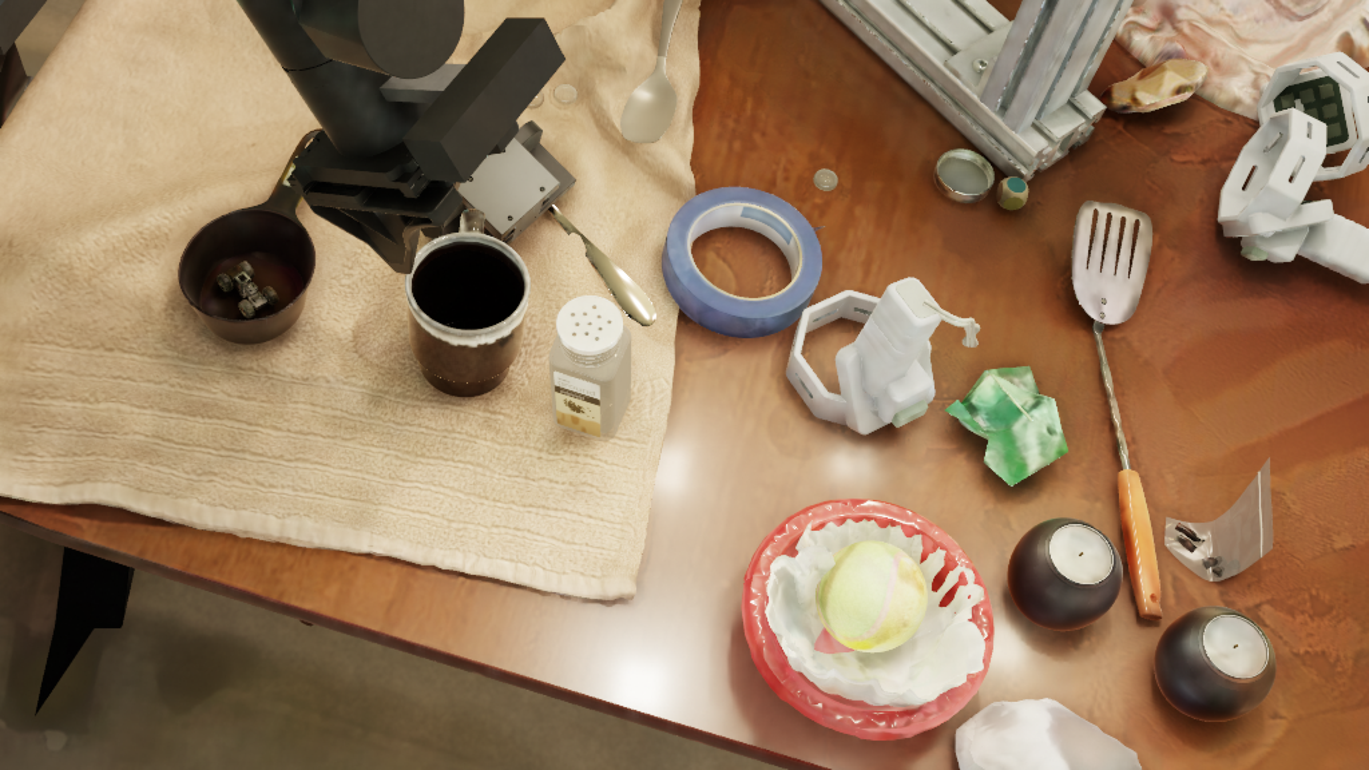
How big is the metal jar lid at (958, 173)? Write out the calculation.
Actual size ≈ 4.4 cm
Endpoints: (937, 162), (990, 189)
Apparent size = sqrt((990 - 937)^2 + (189 - 162)^2) = 59 px
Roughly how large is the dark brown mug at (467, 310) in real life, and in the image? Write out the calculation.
Actual size ≈ 11.8 cm
Endpoints: (467, 210), (467, 397)
Apparent size = 397 - 210 = 187 px
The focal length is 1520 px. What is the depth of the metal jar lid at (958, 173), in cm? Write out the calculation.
Depth = focal length * actual size / apparent size = 1520 * 4.4 / 59 = 113.4 cm
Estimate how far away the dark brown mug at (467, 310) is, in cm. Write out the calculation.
Depth = focal length * actual size / apparent size = 1520 * 11.8 / 187 = 95.9 cm
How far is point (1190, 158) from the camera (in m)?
1.165
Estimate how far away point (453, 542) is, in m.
0.916
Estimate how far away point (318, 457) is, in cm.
93.1
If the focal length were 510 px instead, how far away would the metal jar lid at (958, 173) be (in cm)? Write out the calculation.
Depth = focal length * actual size / apparent size = 510 * 4.4 / 59 = 38.0 cm
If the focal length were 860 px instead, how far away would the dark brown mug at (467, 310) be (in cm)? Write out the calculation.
Depth = focal length * actual size / apparent size = 860 * 11.8 / 187 = 54.3 cm
